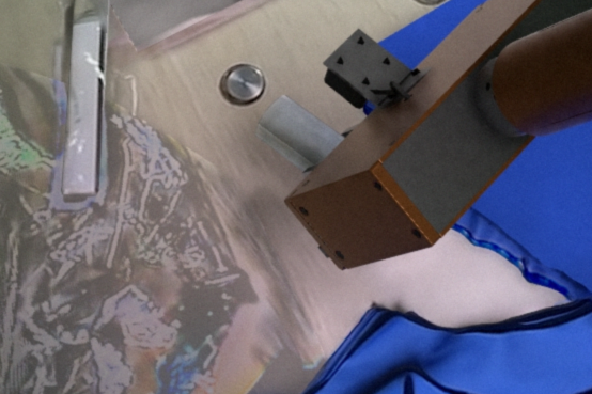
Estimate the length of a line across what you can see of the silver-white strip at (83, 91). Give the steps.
True size ≈ 2.1 cm
Edge pixels: (67, 91), (104, 93)
Size in pixels = √((104 - 67)² + (93 - 91)²) = 37 px
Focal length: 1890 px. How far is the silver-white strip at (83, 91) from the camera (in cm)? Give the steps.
Distance = focal length · true size / size in pixels = 1890 · 2.1 / 37 = 107.3 cm
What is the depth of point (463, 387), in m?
0.963
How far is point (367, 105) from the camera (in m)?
1.047
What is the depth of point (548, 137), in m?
1.013
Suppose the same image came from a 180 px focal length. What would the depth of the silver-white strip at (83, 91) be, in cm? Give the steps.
Distance = focal length · true size / size in pixels = 180 · 2.1 / 37 = 10.2 cm
